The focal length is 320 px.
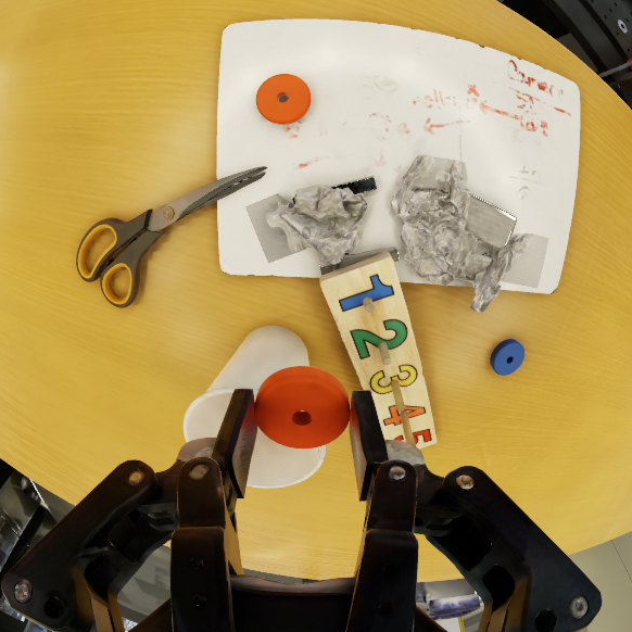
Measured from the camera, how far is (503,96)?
0.17 metres

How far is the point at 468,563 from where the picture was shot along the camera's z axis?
0.07m

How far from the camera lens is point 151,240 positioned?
222mm

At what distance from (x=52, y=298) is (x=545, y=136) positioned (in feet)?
1.62

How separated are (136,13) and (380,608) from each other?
0.37 m

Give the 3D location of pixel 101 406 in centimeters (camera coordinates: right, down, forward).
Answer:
(-26.1, 11.2, 31.5)

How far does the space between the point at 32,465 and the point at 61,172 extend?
0.59 metres

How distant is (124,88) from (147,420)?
0.34 meters

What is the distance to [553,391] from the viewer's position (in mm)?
295

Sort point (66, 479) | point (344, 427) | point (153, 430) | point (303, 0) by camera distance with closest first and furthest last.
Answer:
point (344, 427) < point (303, 0) < point (153, 430) < point (66, 479)

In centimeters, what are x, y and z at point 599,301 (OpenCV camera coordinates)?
(30.9, -1.5, 24.8)

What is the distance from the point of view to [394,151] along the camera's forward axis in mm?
198

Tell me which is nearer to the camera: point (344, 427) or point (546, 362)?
point (344, 427)

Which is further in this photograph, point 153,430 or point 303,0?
point 153,430

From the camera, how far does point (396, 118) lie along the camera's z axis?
188mm

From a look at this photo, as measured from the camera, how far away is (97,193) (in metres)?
0.22

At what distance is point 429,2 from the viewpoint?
14.9cm
